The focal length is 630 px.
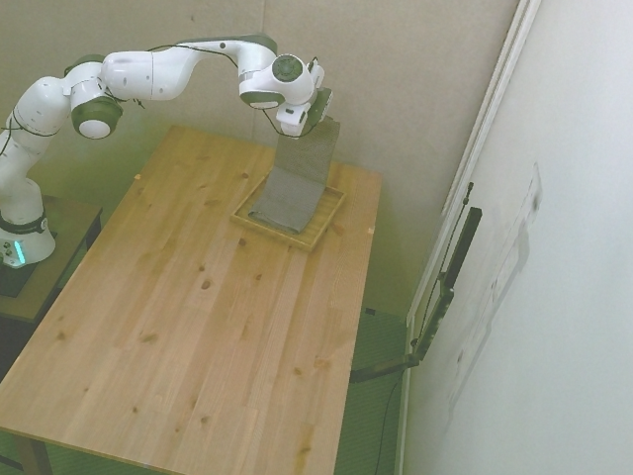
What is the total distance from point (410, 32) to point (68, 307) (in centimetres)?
121.0

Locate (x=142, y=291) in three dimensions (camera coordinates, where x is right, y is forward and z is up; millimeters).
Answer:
(-443, 1608, -137)

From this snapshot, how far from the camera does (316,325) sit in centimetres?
161.5

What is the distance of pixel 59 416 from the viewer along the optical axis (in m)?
1.325

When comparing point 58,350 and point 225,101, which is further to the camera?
point 225,101

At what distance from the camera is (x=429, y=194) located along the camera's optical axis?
2214 millimetres

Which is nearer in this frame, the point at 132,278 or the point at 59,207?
the point at 132,278

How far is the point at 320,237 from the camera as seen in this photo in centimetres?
185.8

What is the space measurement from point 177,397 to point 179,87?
27.92 inches

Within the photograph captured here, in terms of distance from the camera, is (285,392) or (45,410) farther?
(285,392)

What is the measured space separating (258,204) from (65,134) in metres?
0.863

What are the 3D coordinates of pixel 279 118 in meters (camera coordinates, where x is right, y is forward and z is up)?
(-0.096, 1.632, 0.307)

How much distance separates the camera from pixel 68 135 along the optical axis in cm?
225.7

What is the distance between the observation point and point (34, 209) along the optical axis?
1.733 metres

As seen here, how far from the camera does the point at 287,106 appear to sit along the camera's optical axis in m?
1.621

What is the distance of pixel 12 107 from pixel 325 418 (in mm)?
1588

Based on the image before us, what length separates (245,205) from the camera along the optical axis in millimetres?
1902
